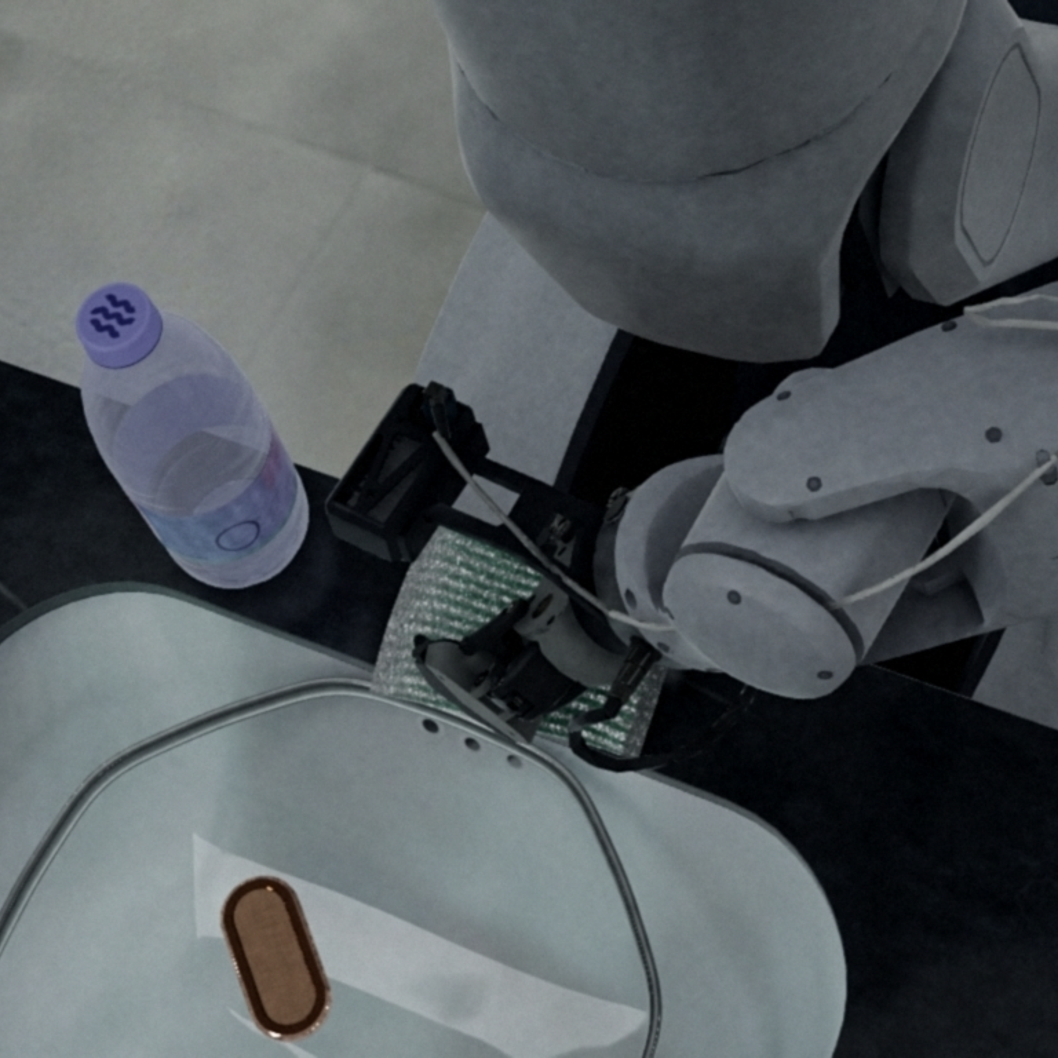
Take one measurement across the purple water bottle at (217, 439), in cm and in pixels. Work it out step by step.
Actual size ≈ 7.1 cm
Opposite edges: (129, 498), (265, 407)
Apparent size = √((265 - 129)² + (498 - 407)²) = 164 px
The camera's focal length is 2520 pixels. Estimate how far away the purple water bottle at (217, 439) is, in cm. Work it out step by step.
Distance from the camera = focal length · actual size / apparent size = 2520 · 7.1 / 164 = 109.1 cm
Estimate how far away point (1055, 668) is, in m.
1.509
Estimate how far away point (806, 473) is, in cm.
84.9
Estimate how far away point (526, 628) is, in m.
1.027
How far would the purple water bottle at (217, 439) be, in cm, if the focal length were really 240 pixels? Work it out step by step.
Distance from the camera = focal length · actual size / apparent size = 240 · 7.1 / 164 = 10.4 cm
